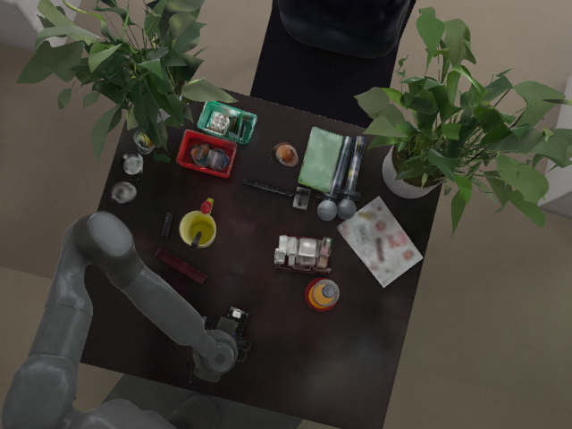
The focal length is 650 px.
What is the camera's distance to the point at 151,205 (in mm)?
1770

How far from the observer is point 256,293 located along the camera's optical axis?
173.4cm

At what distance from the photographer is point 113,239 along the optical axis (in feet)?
4.06

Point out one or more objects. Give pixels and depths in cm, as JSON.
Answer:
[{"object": "potted plant", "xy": [151, 92], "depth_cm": 148.8}, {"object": "yellow cup", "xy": [188, 231], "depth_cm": 174.9}, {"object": "grey headed microphone", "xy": [348, 210], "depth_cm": 171.8}, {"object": "white printed paper", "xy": [374, 244], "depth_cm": 176.0}, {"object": "clear grey rounded disc", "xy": [126, 161], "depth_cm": 178.6}, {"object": "red box", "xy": [224, 144], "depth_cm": 177.9}]

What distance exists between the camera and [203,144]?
1.79m

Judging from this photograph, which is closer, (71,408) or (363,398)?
(71,408)

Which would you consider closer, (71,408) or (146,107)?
(71,408)

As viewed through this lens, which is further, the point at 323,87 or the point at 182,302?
the point at 323,87

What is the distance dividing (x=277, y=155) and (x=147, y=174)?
14.25 inches

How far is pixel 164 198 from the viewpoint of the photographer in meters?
1.77

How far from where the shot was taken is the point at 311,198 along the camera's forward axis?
178.3cm

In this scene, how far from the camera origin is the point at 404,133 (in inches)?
57.06

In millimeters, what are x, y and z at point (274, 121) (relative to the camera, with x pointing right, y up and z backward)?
(-31, 260, -1819)

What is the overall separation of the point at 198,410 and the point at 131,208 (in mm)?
591

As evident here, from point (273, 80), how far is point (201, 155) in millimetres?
499

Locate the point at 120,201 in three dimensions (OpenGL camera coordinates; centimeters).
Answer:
(-45.3, 3.5, -176.5)

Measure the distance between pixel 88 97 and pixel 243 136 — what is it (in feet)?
1.40

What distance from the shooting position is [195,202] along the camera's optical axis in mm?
1774
